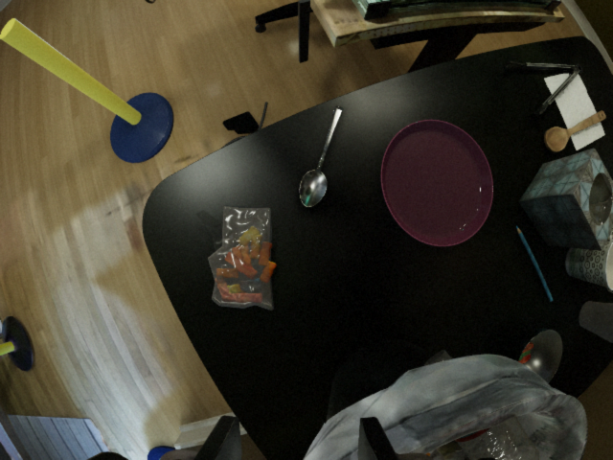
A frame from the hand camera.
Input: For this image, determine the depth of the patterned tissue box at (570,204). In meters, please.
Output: 0.302 m
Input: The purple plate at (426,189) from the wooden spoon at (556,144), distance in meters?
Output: 0.320 m
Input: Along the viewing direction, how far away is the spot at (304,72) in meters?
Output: 1.150 m
